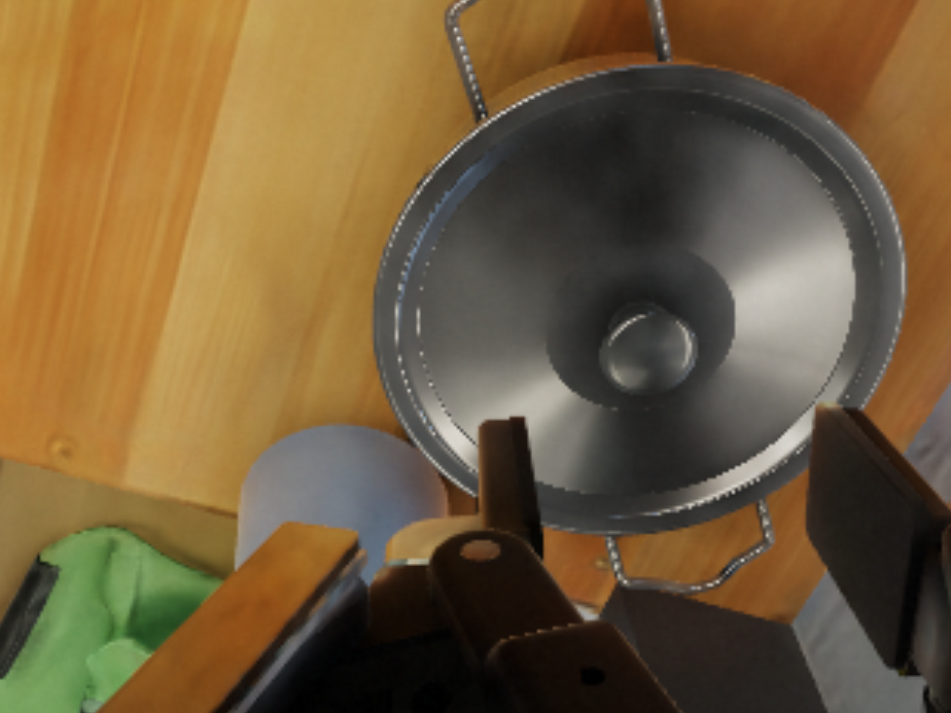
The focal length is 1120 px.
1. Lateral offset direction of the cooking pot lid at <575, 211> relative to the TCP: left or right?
left
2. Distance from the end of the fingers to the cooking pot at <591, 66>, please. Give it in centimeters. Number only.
7.7
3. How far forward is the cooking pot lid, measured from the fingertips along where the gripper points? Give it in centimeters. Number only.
3.7
